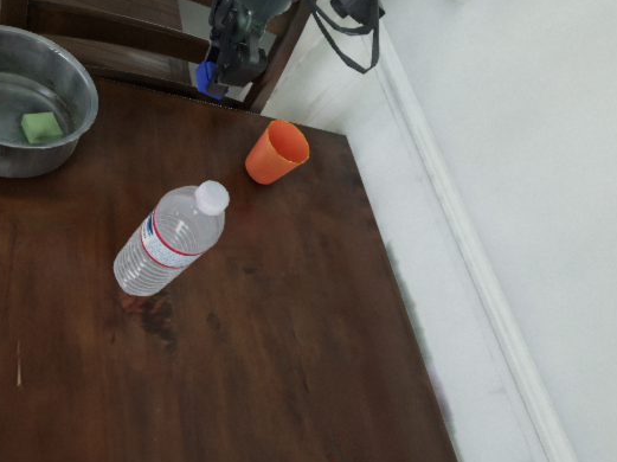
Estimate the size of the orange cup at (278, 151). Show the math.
Real size ≈ 10.4 cm
Opposite edges: (252, 178), (299, 131)
Apparent size = sqrt((299 - 252)^2 + (178 - 131)^2) = 66 px
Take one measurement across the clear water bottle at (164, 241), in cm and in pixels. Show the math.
Real size ≈ 5.9 cm
Opposite edges: (143, 222), (189, 264)
Apparent size = sqrt((189 - 143)^2 + (264 - 222)^2) = 62 px
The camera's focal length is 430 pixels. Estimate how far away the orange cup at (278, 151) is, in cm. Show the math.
Depth = focal length * real size / apparent size = 430 * 10.4 / 66 = 67.8 cm
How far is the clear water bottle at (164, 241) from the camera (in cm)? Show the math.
Depth = focal length * real size / apparent size = 430 * 5.9 / 62 = 40.9 cm
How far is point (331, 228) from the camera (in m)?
0.727
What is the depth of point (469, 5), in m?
0.711
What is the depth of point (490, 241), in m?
0.649
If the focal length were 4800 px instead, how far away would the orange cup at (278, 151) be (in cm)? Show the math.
Depth = focal length * real size / apparent size = 4800 * 10.4 / 66 = 756.4 cm
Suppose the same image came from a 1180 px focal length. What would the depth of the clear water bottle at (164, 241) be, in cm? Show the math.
Depth = focal length * real size / apparent size = 1180 * 5.9 / 62 = 112.3 cm
